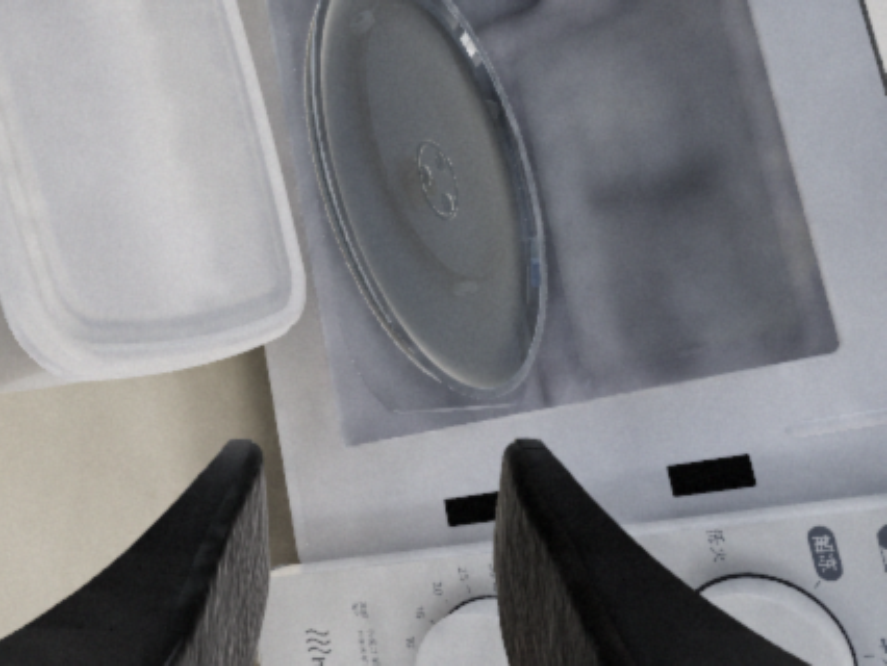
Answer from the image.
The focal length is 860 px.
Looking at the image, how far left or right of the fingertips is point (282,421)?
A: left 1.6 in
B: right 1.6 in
A
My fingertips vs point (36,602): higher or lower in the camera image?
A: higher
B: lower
A
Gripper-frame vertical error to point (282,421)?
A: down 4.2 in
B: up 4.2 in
A
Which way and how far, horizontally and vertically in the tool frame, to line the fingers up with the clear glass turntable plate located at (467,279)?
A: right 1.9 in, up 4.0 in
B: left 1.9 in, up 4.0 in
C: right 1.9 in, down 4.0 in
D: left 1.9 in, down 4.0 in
C
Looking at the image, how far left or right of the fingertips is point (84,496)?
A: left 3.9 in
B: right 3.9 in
A
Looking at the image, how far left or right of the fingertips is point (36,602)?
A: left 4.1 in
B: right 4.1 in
A
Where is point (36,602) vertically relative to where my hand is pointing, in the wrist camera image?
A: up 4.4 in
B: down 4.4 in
B
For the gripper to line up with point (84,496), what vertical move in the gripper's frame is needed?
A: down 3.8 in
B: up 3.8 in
A
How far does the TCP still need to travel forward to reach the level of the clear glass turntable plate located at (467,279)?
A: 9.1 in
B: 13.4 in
B
